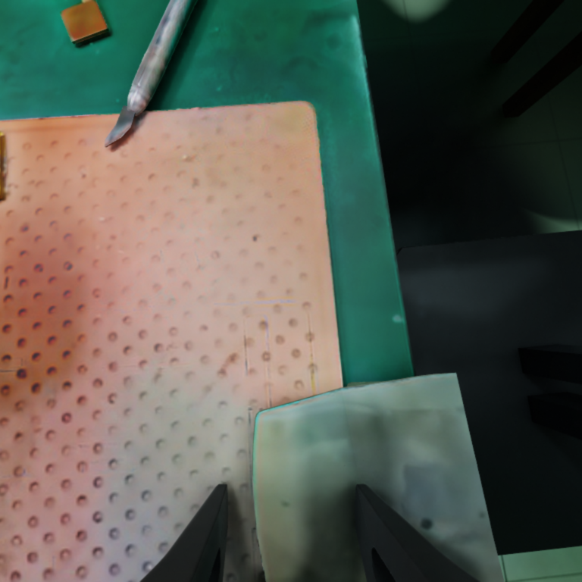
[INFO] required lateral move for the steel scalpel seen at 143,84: left
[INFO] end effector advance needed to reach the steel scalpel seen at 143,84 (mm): 34
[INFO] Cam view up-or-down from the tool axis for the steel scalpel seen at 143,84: up
